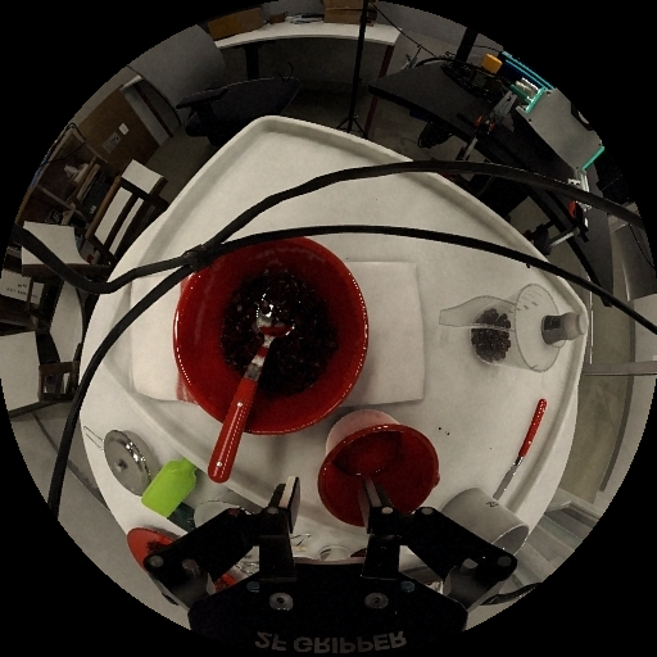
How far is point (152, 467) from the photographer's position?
19.4 centimetres

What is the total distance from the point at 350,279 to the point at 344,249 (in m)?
0.081

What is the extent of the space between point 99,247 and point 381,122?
1.799 m

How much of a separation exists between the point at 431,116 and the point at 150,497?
2.120ft

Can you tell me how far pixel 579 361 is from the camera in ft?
0.660

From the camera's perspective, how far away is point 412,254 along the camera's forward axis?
0.776ft

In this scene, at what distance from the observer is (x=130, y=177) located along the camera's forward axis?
62.3 cm

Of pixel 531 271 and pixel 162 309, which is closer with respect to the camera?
pixel 162 309

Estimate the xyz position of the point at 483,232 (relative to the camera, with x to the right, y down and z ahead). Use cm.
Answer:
(21.0, -13.0, 24.3)

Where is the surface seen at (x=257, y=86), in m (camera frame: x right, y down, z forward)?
(-0.352, -1.197, 0.631)

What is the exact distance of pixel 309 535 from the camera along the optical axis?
0.647 feet

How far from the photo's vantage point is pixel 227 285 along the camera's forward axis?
202 millimetres

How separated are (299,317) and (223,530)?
0.173 m

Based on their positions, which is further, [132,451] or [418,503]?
[132,451]

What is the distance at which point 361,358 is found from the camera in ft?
0.538

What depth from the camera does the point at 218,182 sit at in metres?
0.249

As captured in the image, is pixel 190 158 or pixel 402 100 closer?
pixel 402 100

